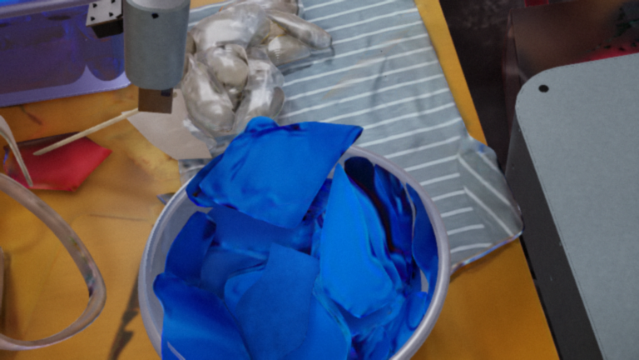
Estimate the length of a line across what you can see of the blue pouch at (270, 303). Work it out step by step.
True size ≈ 5.5 cm
Endpoints: (243, 294), (308, 316)
Size in pixels = √((308 - 243)² + (316 - 294)²) = 69 px
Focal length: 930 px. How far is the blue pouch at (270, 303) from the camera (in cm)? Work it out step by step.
Distance from the camera = focal length × true size / size in pixels = 930 × 5.5 / 69 = 74.1 cm
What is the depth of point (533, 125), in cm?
110.5
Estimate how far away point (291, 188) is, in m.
0.752
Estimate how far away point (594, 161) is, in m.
1.068
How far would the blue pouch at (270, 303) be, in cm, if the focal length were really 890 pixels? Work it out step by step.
Distance from the camera = focal length × true size / size in pixels = 890 × 5.5 / 69 = 70.9 cm
